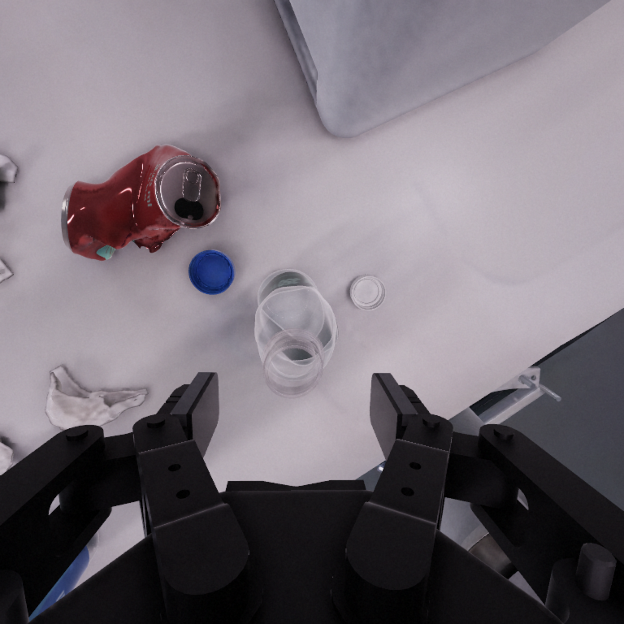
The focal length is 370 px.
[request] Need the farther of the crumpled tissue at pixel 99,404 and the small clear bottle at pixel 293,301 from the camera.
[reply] The farther one is the crumpled tissue.
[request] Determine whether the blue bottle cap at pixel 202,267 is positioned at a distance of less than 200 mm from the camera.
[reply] No.
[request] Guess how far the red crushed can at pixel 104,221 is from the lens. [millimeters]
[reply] About 290 mm from the camera.
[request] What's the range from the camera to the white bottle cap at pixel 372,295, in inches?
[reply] About 13.9 in from the camera.
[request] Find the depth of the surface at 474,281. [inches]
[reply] Its depth is about 14.1 in.
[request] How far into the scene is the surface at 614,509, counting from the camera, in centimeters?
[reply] It's about 7.6 cm away.
